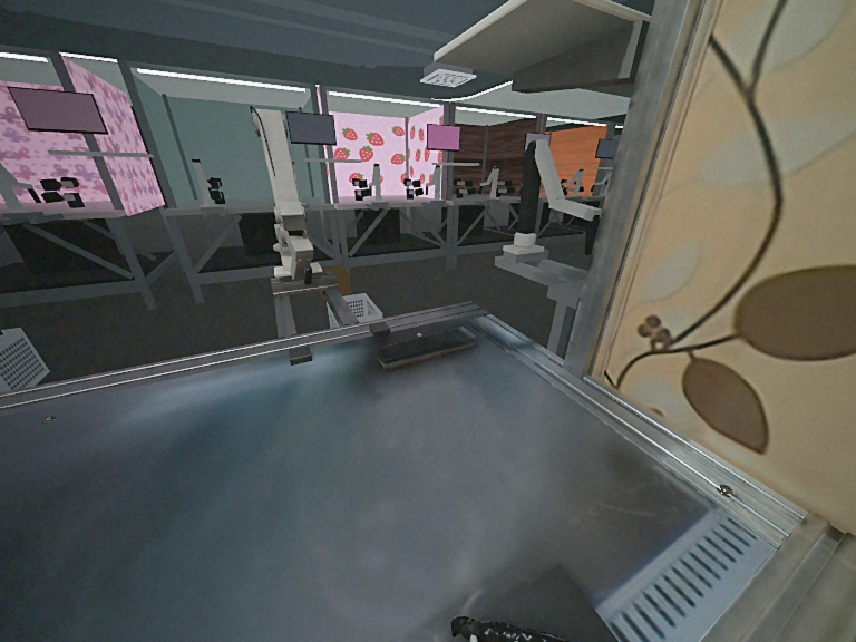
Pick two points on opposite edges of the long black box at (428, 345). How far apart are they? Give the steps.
True size ~ 15.4 cm
Endpoints: (379, 360), (473, 333)
Apparent size = sqrt((473 - 379)**2 + (360 - 333)**2) = 98 px
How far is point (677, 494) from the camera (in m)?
0.257
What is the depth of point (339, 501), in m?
0.250
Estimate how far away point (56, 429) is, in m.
0.316
